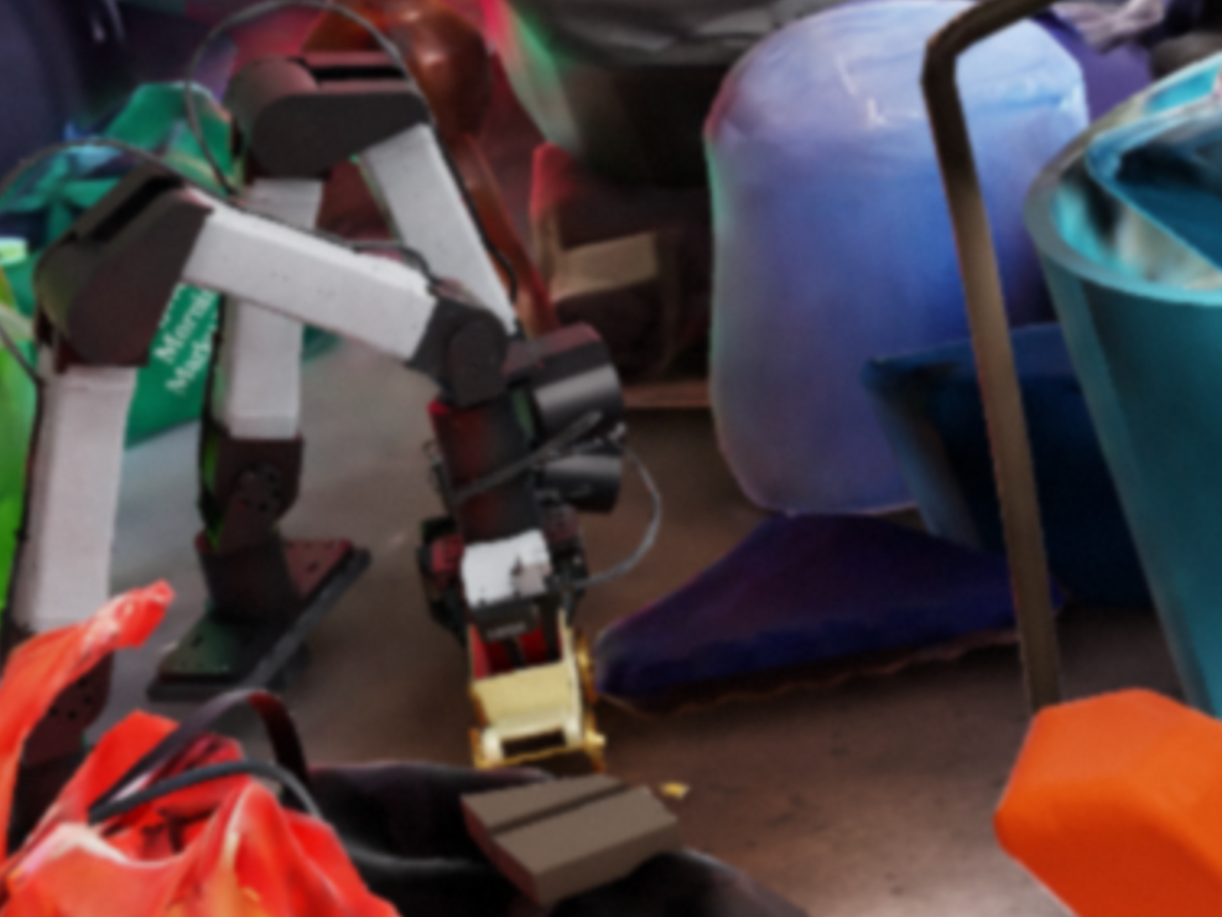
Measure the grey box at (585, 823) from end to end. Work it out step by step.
Real size ≈ 11.0 cm
Endpoints: (487, 857), (659, 799)
Apparent size = √((659 - 487)² + (857 - 799)²) = 182 px
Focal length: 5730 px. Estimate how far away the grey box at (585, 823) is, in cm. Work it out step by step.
Distance = focal length · real size / apparent size = 5730 · 11.0 / 182 = 346.3 cm
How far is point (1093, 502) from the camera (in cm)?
395.2
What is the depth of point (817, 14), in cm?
412.3
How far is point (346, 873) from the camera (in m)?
3.343
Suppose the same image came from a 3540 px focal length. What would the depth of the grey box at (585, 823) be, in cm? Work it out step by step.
Distance = focal length · real size / apparent size = 3540 · 11.0 / 182 = 214.0 cm
